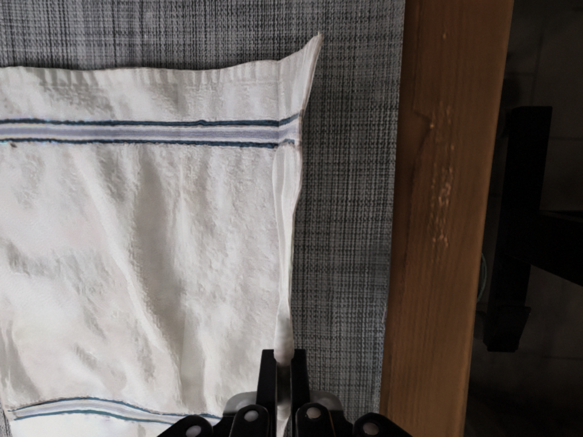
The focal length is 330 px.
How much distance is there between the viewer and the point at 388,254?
0.248 meters

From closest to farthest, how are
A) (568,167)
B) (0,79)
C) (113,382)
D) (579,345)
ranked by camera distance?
(0,79)
(113,382)
(568,167)
(579,345)

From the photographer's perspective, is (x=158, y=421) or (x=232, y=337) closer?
(x=232, y=337)

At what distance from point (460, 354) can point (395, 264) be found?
0.306 feet

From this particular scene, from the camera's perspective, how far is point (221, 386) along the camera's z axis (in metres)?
0.257

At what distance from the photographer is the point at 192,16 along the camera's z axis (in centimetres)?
22.9

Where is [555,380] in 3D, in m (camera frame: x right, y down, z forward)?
(0.757, 0.464, 0.932)

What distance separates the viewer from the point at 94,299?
25.2 centimetres

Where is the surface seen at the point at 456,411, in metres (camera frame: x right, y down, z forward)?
(0.138, 0.161, 0.271)

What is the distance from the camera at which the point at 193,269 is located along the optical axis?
0.253m

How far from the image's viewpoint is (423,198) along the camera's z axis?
0.244 meters

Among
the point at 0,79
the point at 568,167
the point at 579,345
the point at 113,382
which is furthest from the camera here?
the point at 579,345

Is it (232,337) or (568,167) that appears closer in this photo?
(232,337)

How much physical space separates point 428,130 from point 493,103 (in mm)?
49

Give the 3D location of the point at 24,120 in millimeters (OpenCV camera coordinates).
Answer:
(-197, -72, 240)

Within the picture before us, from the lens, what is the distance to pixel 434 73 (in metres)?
0.229

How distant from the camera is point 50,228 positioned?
9.79 inches

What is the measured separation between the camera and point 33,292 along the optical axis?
25.6 cm

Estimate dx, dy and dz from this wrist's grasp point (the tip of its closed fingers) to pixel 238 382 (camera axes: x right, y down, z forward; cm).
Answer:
(-3.8, 5.6, 9.7)

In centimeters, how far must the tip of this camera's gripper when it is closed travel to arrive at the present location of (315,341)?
11.6

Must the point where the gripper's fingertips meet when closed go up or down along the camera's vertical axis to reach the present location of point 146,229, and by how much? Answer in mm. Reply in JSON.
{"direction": "up", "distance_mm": 64}

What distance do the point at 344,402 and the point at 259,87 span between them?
0.829ft

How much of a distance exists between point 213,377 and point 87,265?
5.12 inches

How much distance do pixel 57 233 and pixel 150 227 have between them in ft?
0.241

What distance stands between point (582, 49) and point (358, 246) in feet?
3.129

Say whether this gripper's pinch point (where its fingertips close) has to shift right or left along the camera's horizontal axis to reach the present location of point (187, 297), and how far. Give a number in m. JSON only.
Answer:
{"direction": "left", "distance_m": 0.079}
